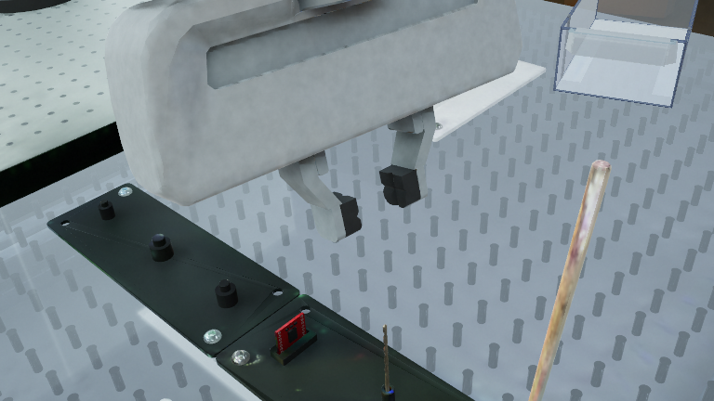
The distance from the camera to the black plate near (169, 255) is 458 mm.
The depth at the spot at (377, 59) is 299 mm.
The thin wooden stick near (601, 184) lies at a distance from the black plate near (169, 255) of about 321 mm.
The camera sees the thin wooden stick near (601, 184) at a depth of 209 mm.
The distance separating the spot at (65, 0) and the spot at (249, 22) is roughly 735 mm.
The range from the camera to the spot at (249, 22) is 257 mm.
The spot at (65, 0) is at a depth of 884 mm.
